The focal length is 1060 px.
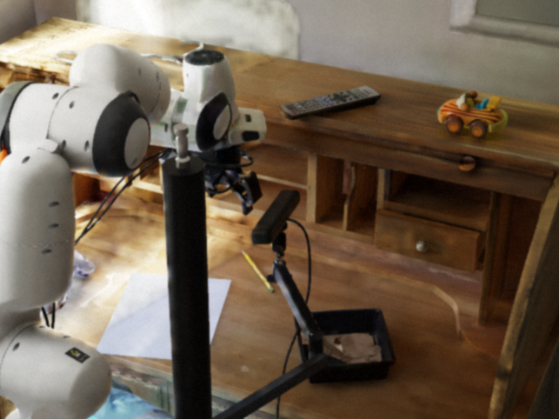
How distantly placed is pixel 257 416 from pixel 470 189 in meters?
0.602

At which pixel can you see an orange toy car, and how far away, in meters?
[475, 119], 1.864 meters

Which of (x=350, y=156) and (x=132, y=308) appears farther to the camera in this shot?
(x=132, y=308)

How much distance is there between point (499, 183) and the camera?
185.6 centimetres

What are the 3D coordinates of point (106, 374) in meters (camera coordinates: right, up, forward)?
(-0.229, -0.218, 1.402)

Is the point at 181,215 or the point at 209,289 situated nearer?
the point at 181,215

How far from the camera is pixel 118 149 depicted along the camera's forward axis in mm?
1355

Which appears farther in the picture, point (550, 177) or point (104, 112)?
point (550, 177)

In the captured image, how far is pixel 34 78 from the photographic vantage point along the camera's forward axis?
2.236 m

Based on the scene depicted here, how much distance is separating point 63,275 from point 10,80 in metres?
0.988

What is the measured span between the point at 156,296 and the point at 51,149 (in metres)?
0.873

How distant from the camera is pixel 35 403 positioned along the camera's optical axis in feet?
4.552

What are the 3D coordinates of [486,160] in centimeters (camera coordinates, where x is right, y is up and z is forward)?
(36.6, 8.7, 187.2)

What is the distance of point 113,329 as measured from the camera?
2099 millimetres

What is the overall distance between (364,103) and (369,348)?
0.465 m

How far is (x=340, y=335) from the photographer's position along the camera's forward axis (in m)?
2.041

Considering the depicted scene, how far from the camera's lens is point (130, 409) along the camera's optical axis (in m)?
1.812

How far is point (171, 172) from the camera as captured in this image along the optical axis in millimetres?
850
